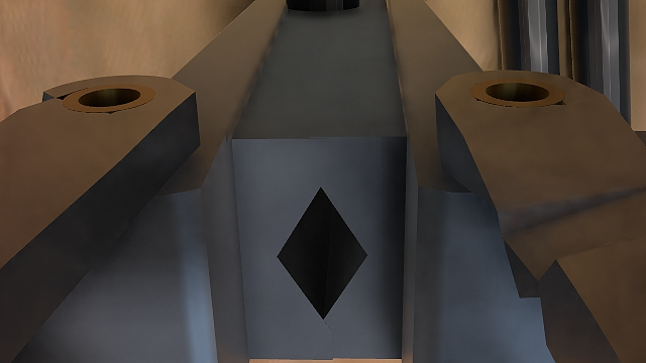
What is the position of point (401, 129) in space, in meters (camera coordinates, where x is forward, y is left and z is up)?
(0.059, -0.006, 0.004)

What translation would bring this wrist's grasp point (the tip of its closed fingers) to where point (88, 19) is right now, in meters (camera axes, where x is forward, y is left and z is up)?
(0.006, 0.039, 0.009)

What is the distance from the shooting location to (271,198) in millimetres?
61

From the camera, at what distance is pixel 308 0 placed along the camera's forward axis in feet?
0.33

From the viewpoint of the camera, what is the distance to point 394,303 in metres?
0.06

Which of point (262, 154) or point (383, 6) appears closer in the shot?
point (262, 154)

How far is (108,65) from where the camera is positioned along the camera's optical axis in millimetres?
120

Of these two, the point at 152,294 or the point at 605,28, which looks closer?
the point at 152,294

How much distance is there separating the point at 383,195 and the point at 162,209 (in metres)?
0.02

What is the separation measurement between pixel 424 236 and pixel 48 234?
24 mm

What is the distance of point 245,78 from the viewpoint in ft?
0.23

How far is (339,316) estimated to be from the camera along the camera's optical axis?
65mm

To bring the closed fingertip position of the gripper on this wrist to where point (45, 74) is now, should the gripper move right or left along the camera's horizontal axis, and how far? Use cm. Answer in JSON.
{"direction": "left", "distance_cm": 4.6}

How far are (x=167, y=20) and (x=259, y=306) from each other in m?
0.07

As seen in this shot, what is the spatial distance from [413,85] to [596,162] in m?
0.03

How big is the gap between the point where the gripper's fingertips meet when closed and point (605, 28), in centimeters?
4.4

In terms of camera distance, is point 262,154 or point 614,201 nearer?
point 614,201

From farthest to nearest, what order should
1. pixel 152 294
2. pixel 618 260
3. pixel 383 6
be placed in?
pixel 383 6 > pixel 152 294 > pixel 618 260

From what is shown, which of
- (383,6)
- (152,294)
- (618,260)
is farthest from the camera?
(383,6)

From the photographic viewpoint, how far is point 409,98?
0.06 meters

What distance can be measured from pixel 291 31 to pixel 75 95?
4.5 cm

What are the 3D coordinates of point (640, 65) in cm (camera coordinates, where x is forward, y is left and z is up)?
(13.2, -5.5, 2.0)

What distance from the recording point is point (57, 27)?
0.12 meters

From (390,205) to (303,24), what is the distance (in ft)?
0.14

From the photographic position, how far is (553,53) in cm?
12.2

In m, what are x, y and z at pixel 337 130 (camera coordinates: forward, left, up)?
(0.059, -0.001, 0.004)
